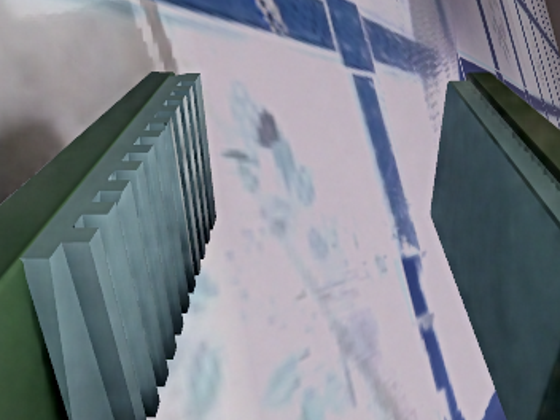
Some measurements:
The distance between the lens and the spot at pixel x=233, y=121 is 0.165 m.
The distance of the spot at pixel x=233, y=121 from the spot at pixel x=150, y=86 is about 0.094 m.
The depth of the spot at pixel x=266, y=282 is 0.158 m.
